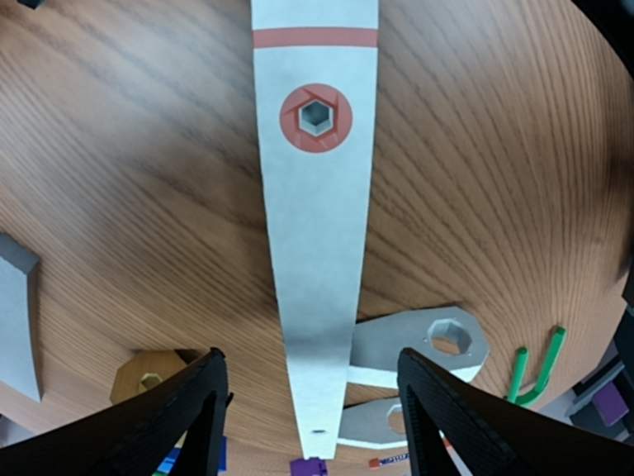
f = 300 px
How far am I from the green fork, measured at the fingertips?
22.3 cm
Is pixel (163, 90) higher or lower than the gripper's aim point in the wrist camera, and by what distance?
Up 8.6 cm
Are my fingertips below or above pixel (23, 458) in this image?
Above
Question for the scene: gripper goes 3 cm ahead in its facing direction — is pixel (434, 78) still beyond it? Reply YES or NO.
NO
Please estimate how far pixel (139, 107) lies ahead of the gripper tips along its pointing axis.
0.8 cm
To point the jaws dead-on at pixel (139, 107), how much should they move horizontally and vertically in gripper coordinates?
Left 5.0 cm; up 8.2 cm
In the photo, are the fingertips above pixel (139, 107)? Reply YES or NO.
NO
